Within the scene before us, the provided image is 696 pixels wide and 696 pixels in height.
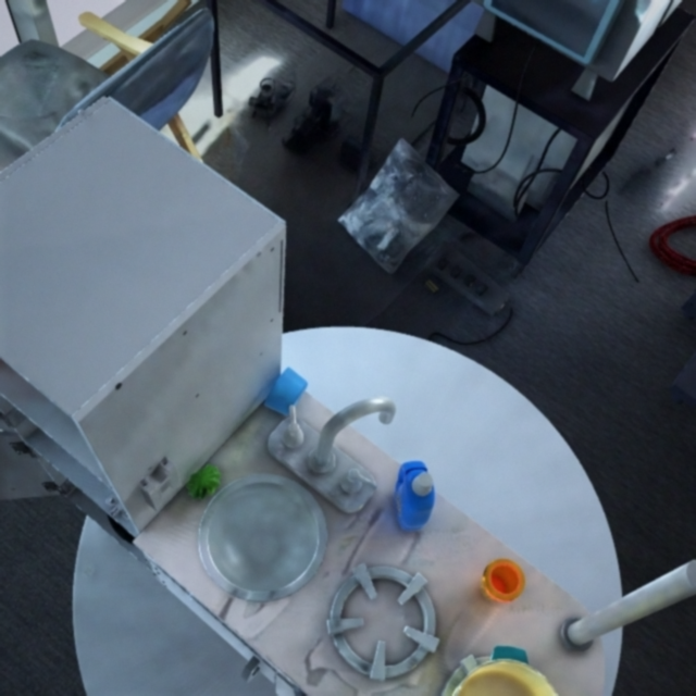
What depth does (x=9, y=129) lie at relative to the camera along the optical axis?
221.7 centimetres

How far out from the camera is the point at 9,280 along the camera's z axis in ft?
2.455

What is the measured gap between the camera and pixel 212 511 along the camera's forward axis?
1043mm

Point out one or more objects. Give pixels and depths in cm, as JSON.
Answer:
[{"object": "blue box", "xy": [287, 395], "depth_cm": 107.2}, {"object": "black metal-frame stand", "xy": [563, 75], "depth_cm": 214.0}, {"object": "green toy vegetable", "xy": [207, 485], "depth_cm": 103.3}, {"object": "sink basin", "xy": [282, 522], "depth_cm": 110.1}, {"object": "blue detergent bottle", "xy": [406, 504], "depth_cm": 99.1}, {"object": "power strip", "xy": [488, 290], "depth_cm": 261.4}]

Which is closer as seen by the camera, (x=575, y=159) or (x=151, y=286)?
(x=151, y=286)

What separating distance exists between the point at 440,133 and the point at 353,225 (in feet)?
1.409

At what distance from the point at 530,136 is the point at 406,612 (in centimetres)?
178.7

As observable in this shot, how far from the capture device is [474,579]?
1.036 metres

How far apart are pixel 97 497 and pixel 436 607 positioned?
49.2 cm

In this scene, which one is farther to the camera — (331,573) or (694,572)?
(331,573)

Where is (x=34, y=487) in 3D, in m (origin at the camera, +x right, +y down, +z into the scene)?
(-0.537, 0.239, 1.371)

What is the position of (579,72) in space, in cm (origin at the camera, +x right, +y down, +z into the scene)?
(62.1, -74.1, 215.1)

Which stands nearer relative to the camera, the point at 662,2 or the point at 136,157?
the point at 136,157

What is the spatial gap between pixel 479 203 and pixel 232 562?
6.017 ft

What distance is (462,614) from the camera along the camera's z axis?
1.014 meters

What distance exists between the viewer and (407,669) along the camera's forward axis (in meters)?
0.966

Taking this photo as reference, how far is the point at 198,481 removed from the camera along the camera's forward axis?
1032 mm

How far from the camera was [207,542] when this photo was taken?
1025 mm
